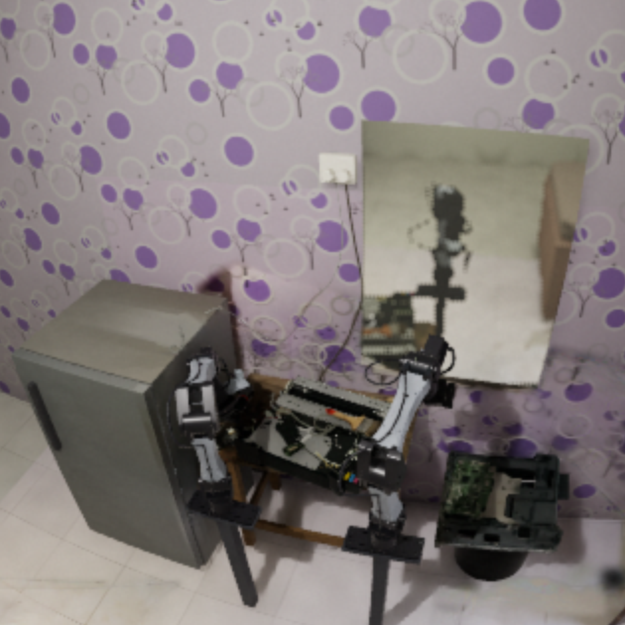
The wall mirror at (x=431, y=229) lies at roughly 1.53 meters from the camera.
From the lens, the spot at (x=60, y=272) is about 2.11 meters away.
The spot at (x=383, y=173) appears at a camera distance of 1.47 meters.
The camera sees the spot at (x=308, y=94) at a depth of 1.40 meters.
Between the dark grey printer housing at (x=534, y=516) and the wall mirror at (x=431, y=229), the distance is 1.03 meters.
